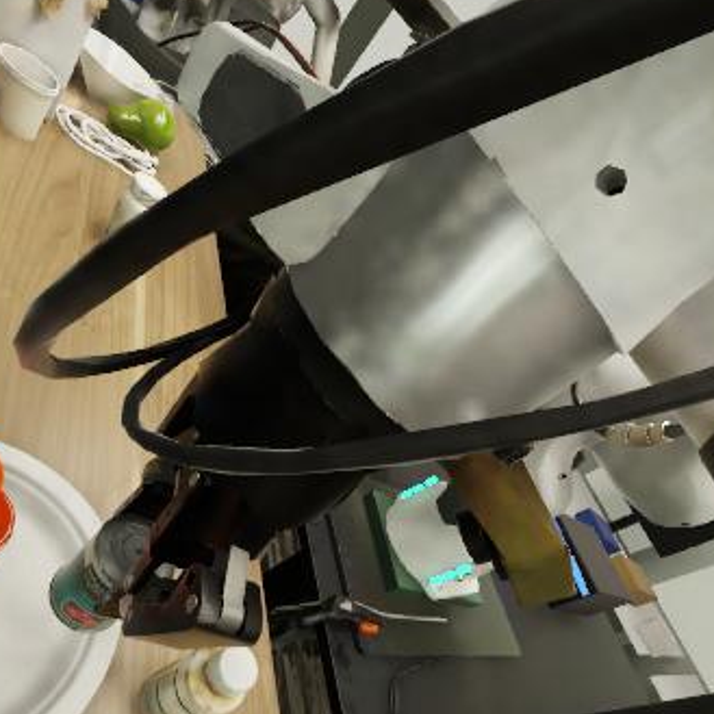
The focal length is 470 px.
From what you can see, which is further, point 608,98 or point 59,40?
point 59,40

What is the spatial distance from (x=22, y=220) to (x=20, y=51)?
210 millimetres

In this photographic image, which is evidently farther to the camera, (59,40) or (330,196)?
(59,40)

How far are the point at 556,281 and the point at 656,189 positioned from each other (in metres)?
0.019

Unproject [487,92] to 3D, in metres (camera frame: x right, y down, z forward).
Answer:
(0.008, -0.016, 0.041)

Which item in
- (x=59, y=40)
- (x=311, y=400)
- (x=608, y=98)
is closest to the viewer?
(x=608, y=98)

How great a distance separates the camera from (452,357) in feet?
0.368

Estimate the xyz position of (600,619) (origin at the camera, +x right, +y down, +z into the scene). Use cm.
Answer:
(65.8, 73.8, 125.7)

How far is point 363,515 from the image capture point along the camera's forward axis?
2.392 feet

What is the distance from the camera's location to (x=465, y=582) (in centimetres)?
74.8

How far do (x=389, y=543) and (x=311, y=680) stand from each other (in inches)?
49.94

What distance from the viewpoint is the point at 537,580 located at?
0.507 feet

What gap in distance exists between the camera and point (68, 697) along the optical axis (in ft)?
0.671

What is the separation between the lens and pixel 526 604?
167 millimetres

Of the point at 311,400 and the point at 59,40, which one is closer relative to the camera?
the point at 311,400

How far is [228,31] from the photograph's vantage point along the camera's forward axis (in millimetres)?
137

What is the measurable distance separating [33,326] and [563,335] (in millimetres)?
101

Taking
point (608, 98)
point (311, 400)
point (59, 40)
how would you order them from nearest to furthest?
1. point (608, 98)
2. point (311, 400)
3. point (59, 40)

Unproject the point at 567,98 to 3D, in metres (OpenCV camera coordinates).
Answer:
(0.034, -0.039, 0.104)

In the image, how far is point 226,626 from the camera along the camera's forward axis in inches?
5.12

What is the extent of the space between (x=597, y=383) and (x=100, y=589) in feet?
1.890

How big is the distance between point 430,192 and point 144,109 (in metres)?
0.807

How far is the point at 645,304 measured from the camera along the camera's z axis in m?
0.114
